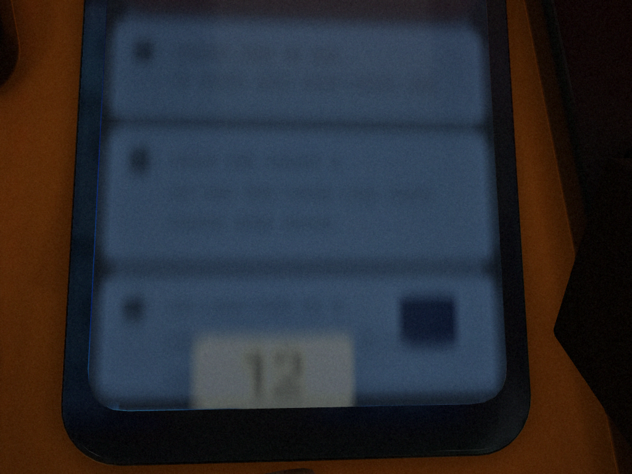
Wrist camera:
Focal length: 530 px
Prompt: Left of the end effector or right of it, where's point 152,104?
Response: Left

Prompt: how far r the fingers from point 309,186
Response: 1.8 centimetres

Prompt: What planar nudge makes the fingers point straight at point 194,48?
Response: Left by 1.3 centimetres, then up by 2.0 centimetres

Prompt: How much does the wrist need to advance for the fingertips to be even with point 152,104?
Response: 2.5 centimetres

Prompt: How much approach distance remains between the fingertips and point 194,48?
Response: 3.1 centimetres

